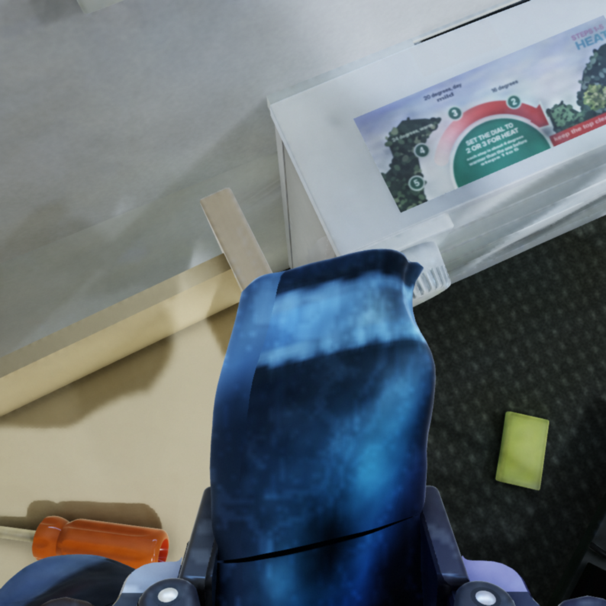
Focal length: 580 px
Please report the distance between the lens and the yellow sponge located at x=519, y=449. 37 inches
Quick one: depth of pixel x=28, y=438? 17 inches
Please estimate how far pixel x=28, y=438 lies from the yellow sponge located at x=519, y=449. 30 inches
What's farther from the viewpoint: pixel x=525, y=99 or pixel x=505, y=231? pixel x=505, y=231
